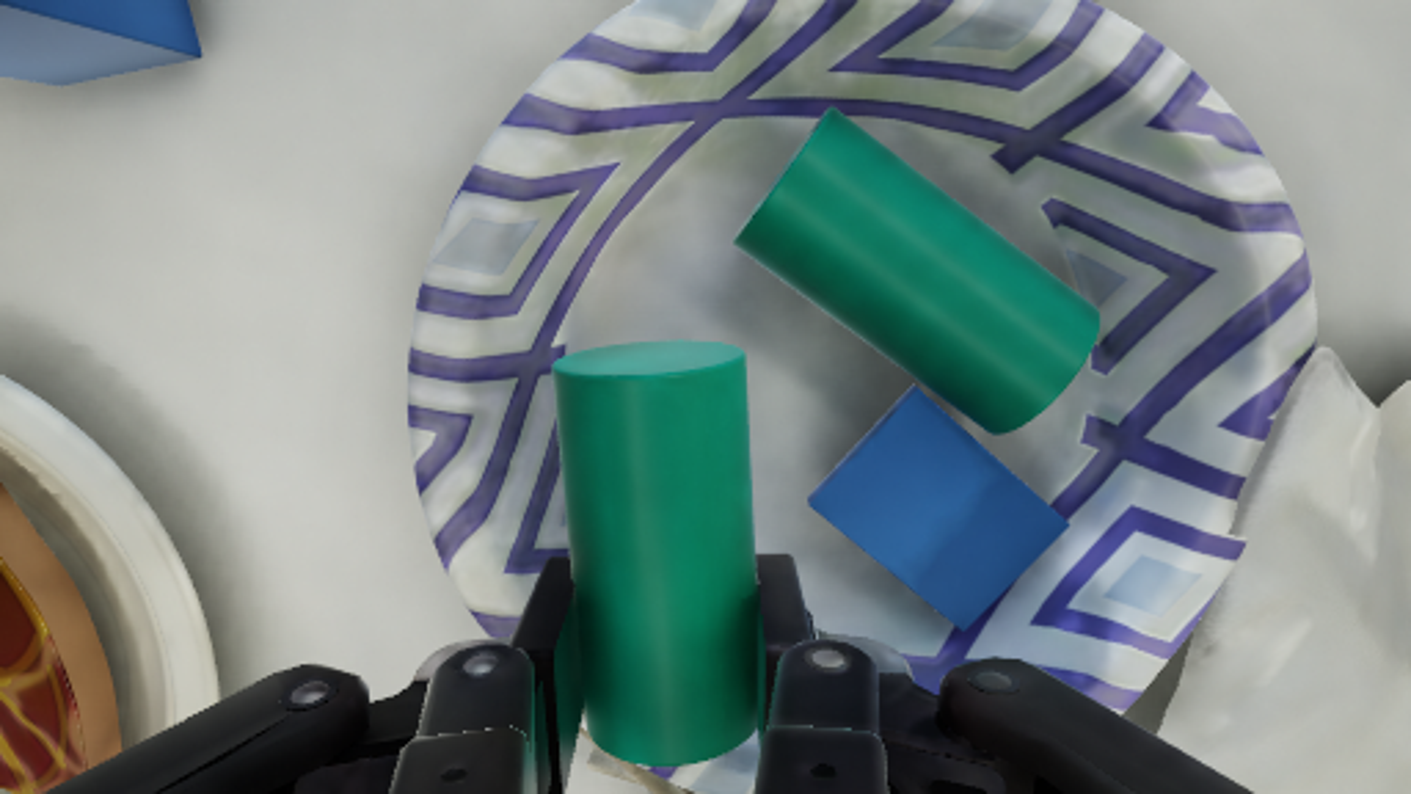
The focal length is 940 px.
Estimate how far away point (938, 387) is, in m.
0.166
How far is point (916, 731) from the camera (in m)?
0.107
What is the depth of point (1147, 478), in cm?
17.0
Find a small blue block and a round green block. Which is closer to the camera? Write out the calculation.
Small blue block: at (954, 503), depth ≈ 17.4 cm
Round green block: at (671, 610), depth ≈ 13.4 cm
Depths: 13.4 < 17.4
Closer: round green block
